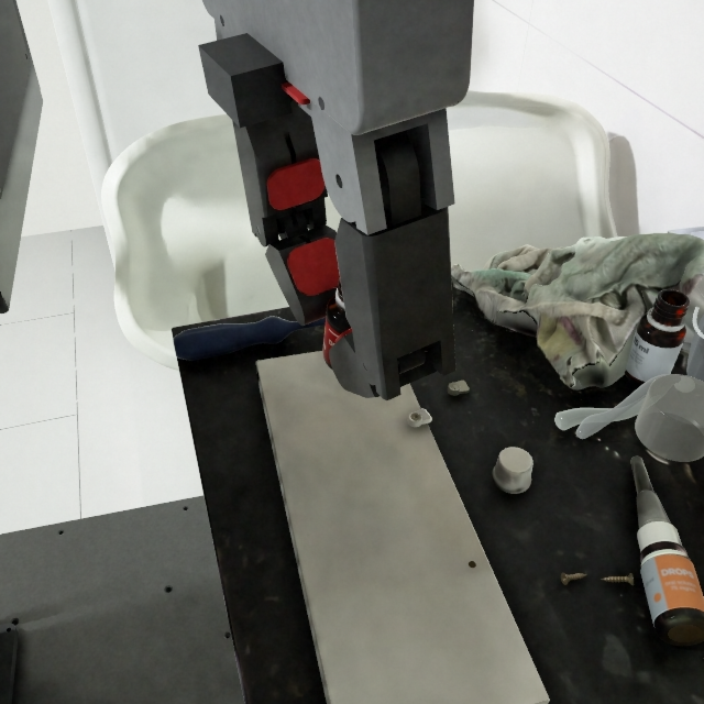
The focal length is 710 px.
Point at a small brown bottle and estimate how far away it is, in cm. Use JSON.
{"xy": [646, 356], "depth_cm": 49.2}
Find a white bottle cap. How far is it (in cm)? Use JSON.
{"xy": [520, 469], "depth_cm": 42.9}
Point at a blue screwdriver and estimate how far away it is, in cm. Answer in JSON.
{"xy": [204, 348], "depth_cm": 51.3}
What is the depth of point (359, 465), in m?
0.430
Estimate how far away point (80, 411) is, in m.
1.899
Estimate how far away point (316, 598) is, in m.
0.364
